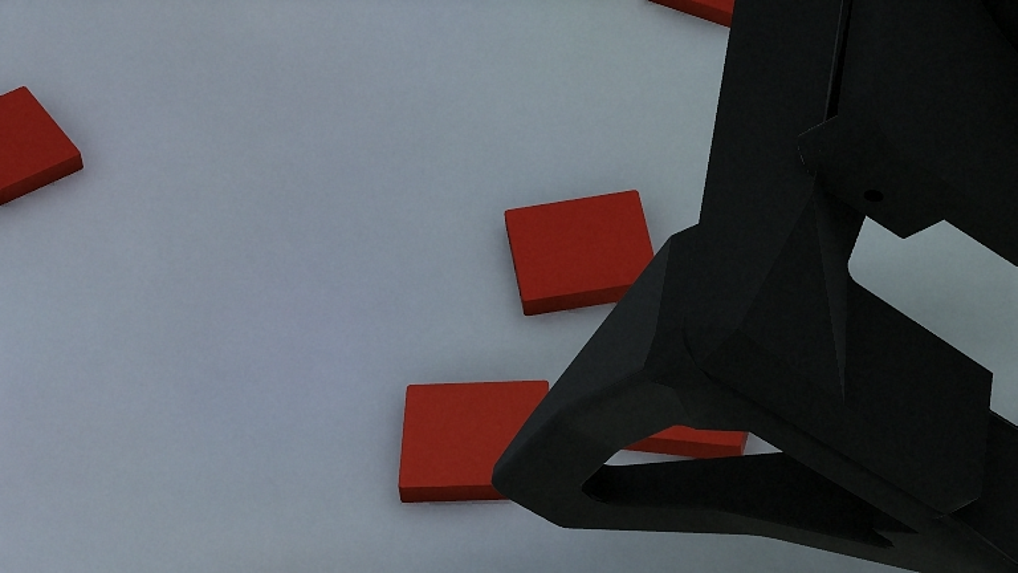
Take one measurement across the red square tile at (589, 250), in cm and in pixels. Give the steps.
True size ≈ 2.6 cm
Edge pixels: (513, 263), (650, 241)
Size in pixels = sqrt((650 - 513)^2 + (263 - 241)^2) = 139 px
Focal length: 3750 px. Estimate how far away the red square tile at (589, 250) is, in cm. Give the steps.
Distance from the camera = focal length * true size / size in pixels = 3750 * 2.6 / 139 = 70.1 cm
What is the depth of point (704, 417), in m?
0.459
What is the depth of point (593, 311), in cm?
69.4
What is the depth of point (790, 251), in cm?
44.6
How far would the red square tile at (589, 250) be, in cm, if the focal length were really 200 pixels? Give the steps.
Distance from the camera = focal length * true size / size in pixels = 200 * 2.6 / 139 = 3.7 cm
